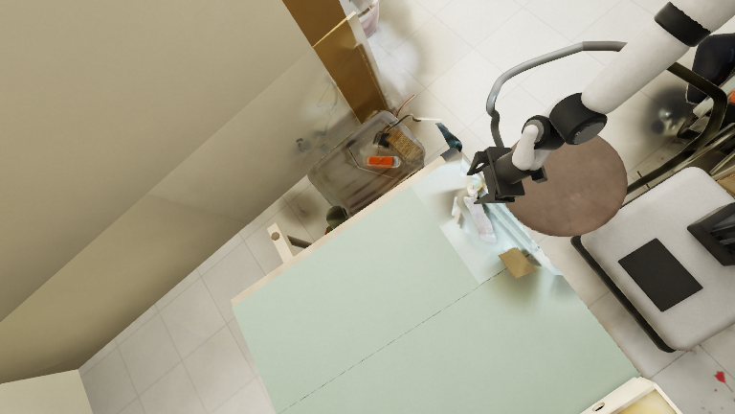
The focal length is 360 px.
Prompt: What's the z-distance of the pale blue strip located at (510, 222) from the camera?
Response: That's 79 centimetres.

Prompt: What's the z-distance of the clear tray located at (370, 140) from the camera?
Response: That's 158 centimetres.

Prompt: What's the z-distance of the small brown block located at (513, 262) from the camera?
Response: That's 77 centimetres.

